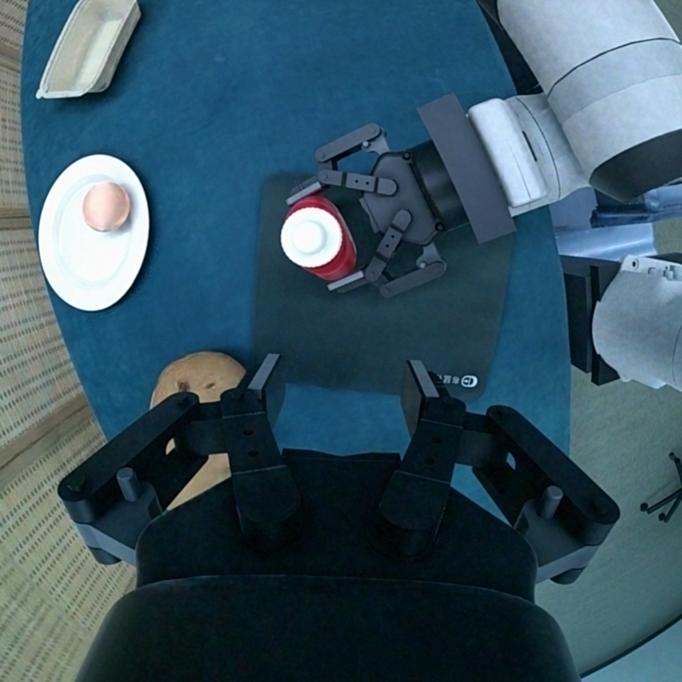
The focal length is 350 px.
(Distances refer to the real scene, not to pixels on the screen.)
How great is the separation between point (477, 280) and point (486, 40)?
321 millimetres

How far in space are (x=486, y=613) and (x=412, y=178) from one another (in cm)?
27.6

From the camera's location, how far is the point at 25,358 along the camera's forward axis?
21.27 inches

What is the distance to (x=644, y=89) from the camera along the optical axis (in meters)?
0.084

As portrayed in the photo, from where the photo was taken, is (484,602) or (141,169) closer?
(484,602)

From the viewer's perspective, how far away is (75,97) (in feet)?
1.053

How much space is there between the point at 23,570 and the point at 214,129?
0.827 m

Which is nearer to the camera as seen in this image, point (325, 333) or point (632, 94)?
point (632, 94)

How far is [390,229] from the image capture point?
268mm

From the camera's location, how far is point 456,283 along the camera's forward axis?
1.277 ft

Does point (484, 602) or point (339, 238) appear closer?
point (484, 602)

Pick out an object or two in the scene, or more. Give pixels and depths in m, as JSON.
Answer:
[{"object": "beige rectangular food box", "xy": [86, 59], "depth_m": 0.301}]

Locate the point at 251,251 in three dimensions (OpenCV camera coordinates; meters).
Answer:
(-0.103, -0.102, 0.386)

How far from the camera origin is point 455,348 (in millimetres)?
410

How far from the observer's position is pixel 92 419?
0.702 metres

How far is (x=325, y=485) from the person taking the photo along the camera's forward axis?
7.6 cm

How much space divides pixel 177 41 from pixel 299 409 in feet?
1.715

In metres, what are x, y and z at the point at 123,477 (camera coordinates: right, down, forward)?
(-0.052, 0.032, 0.068)
